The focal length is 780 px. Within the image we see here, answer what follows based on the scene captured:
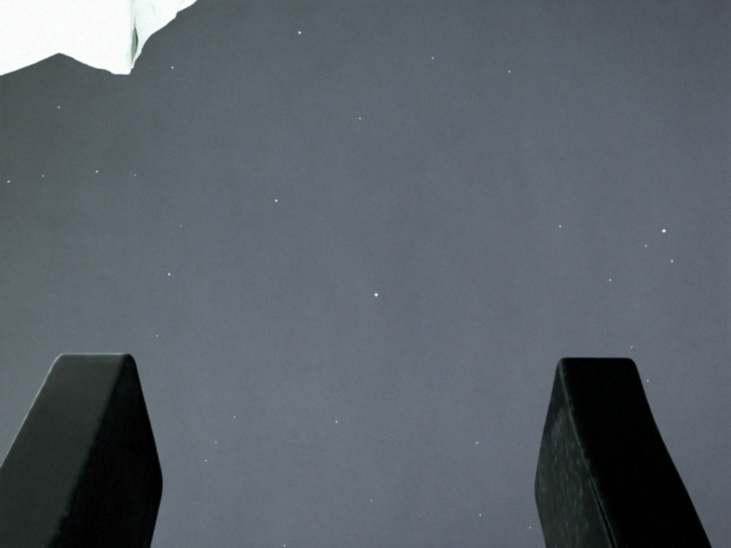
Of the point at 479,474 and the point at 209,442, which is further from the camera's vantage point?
the point at 209,442

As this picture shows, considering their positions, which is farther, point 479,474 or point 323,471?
point 323,471

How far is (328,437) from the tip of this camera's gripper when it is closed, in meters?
0.303

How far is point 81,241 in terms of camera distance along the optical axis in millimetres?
372

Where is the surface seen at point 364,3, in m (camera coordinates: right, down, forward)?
(0.000, -0.101, 0.291)

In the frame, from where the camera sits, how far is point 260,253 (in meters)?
0.349

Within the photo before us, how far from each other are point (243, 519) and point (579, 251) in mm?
236

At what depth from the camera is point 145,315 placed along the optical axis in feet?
1.249

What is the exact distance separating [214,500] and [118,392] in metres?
0.370

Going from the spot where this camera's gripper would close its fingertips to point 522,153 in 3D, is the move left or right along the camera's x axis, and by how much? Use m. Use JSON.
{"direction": "right", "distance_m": 0.062}

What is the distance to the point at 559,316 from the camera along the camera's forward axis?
0.325 m

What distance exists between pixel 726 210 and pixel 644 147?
0.126 ft

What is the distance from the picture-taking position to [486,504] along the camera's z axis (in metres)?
0.376

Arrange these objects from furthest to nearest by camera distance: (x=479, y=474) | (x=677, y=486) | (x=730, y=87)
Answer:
1. (x=479, y=474)
2. (x=730, y=87)
3. (x=677, y=486)

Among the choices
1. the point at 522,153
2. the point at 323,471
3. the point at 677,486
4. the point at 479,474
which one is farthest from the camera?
the point at 323,471

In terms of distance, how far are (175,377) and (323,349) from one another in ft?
0.275

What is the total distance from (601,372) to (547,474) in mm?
14

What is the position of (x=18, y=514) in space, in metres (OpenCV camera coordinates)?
(-0.028, 0.019, 0.062)

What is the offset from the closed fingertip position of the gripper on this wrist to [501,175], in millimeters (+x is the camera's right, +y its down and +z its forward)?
(55, -55, 218)

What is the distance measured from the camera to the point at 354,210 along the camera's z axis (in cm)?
32.8

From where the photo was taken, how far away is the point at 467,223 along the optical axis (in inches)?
12.51

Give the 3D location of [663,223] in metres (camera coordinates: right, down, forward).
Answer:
(0.113, -0.019, 0.297)

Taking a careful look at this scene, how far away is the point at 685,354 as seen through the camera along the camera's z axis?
317mm

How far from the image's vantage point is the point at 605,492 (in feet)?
0.211

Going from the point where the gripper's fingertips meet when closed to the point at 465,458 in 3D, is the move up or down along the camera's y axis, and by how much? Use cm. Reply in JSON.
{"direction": "down", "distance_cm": 7.1}

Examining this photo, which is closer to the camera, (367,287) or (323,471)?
(367,287)

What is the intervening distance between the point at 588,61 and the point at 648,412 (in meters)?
0.232
